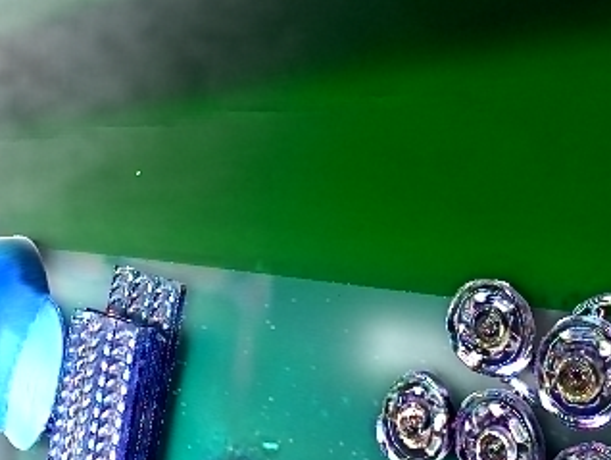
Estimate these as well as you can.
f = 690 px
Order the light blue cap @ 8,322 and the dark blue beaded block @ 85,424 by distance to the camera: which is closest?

The dark blue beaded block is in front.

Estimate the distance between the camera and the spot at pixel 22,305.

Depth: 735mm.

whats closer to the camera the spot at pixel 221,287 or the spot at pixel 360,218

The spot at pixel 360,218 is nearer the lens.

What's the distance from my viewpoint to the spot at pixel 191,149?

Maybe 604mm.

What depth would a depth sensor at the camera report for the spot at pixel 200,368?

555mm, roughly.

